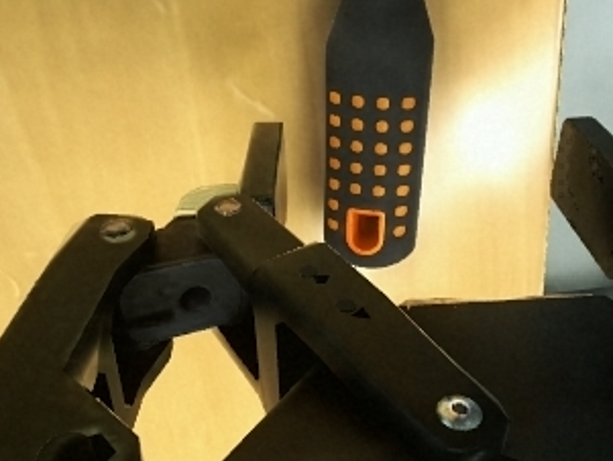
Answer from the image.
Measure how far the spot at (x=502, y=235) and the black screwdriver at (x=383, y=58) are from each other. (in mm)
The vector from the spot at (x=502, y=235) to the black screwdriver at (x=383, y=58) has a length of 90 mm.
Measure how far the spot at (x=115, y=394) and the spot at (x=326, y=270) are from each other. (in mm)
The vector from the spot at (x=115, y=394) to the spot at (x=326, y=270) has a length of 37 mm.
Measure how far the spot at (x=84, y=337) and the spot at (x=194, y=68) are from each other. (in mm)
The vector from the spot at (x=84, y=337) to the spot at (x=194, y=68) has a length of 115 mm.
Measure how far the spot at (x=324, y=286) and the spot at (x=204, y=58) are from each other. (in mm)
The vector from the spot at (x=324, y=286) to the spot at (x=204, y=58) has a length of 116 mm.
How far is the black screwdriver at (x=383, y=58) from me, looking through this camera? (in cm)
The black screwdriver at (x=383, y=58) lies at roughly 15.5 cm from the camera.
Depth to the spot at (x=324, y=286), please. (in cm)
The spot at (x=324, y=286) has a depth from the camera of 8.7 cm.
